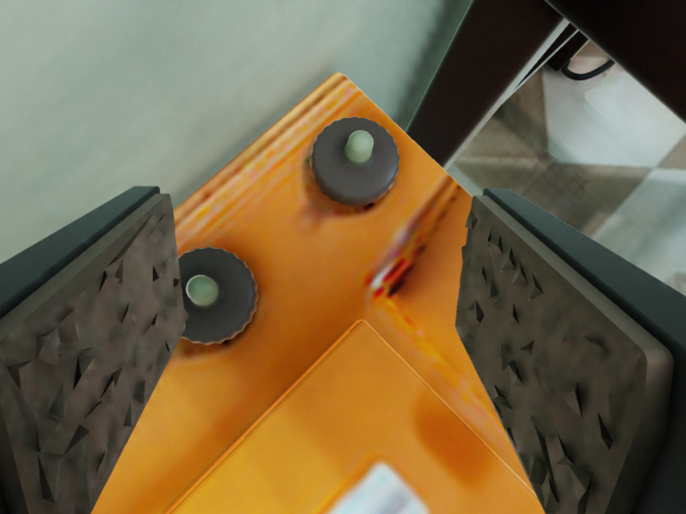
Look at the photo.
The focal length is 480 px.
- Give the depth of the spot at pixel [212, 100] relative to the camera.
(1) 26.2 cm
(2) 15.4 cm
- 2
- how far is the spot at pixel [131, 292] from the spot at pixel [300, 292] in real life
(1) 12.5 cm
(2) 7.6 cm
(3) 4.6 cm
(4) 20.7 cm
- 1
- I'm wondering how far the spot at pixel [436, 362] is from the spot at pixel [681, 109].
(1) 13.1 cm
(2) 27.9 cm
- 1
- Give me the depth of the spot at pixel [571, 275].
(1) 17.0 cm
(2) 31.7 cm
(3) 9.1 cm
(4) 4.9 cm
- 4
- Give me the range from the camera to the spot at pixel [681, 109].
(1) 18.4 cm
(2) 39.7 cm
- 1
- depth from camera for the spot at pixel [437, 458]
(1) 95.7 cm
(2) 30.5 cm
(3) 54.0 cm
(4) 17.2 cm
- 4
- Between the spot at pixel [300, 292] and the spot at pixel [131, 292], what's closest to the camera?
(1) the spot at pixel [300, 292]
(2) the spot at pixel [131, 292]
- 2
